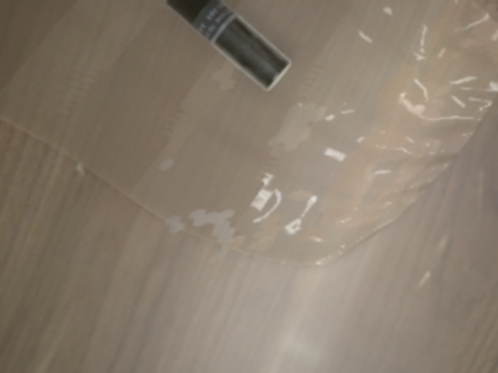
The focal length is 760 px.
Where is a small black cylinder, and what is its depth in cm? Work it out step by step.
Position in the image: (252, 50)
Endpoints: (215, 48), (242, 18)
Size in pixels = sqrt((242 - 215)**2 + (48 - 18)**2) = 40 px
True size ~ 1.9 cm
Depth = focal length * true size / size in pixels = 760 * 1.9 / 40 = 36.1 cm
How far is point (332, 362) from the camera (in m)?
0.389
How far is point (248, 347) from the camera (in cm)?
38.7
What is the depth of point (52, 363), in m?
0.386
